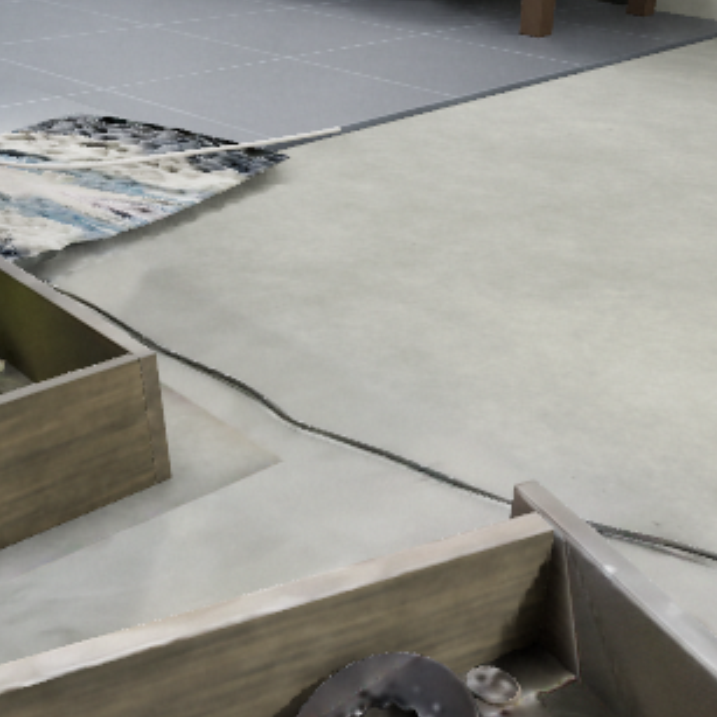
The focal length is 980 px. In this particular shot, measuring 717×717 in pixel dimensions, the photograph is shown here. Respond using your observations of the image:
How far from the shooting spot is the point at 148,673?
458 mm

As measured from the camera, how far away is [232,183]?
137.3cm

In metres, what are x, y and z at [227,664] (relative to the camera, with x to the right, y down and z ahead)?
(-0.064, 0.150, 0.475)

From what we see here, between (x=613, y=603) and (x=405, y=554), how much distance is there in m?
0.113

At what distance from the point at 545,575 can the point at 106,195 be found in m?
0.926

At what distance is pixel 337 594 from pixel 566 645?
0.503ft

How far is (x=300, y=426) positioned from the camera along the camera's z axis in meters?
0.841

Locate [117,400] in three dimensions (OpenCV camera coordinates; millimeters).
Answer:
(-169, 32, 719)

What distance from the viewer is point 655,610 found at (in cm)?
47.0

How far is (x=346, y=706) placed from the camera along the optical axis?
1.595 ft

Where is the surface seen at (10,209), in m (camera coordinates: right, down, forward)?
(-0.404, -0.169, 1.229)

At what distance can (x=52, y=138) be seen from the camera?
1485 millimetres

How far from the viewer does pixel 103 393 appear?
2.329 feet

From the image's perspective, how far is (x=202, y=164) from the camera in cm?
142.7

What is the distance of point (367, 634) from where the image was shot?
0.506 metres
